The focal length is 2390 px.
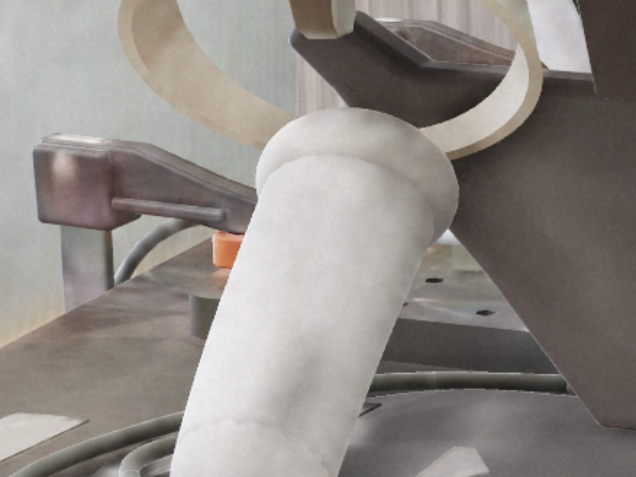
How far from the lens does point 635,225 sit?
0.545 meters

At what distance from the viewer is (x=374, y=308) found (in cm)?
49.3

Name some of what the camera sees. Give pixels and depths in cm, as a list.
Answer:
- clamp [115, 196]: 71.4 cm
- hand controller [260, 422]: 46.2 cm

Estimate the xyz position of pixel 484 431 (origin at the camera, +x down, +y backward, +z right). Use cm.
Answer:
(4.6, -56.7, 4.0)

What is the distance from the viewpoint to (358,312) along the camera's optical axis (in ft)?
1.602

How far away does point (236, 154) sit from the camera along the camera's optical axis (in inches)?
41.16

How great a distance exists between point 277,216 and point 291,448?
0.062 metres

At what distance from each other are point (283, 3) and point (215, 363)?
0.609m

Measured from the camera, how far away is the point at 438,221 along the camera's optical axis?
1.718 ft

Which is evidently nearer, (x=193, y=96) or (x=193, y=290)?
(x=193, y=96)

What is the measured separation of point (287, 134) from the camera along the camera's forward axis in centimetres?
51.9

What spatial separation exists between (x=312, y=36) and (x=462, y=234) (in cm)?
6.3

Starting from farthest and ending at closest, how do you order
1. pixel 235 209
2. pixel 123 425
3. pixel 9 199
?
pixel 9 199, pixel 235 209, pixel 123 425

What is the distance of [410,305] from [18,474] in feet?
0.475

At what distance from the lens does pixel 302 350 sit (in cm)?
47.5

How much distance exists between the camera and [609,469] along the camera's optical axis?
54.0cm

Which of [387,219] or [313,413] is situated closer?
[313,413]

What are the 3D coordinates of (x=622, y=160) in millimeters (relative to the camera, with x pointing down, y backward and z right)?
(-18, -542, 69)
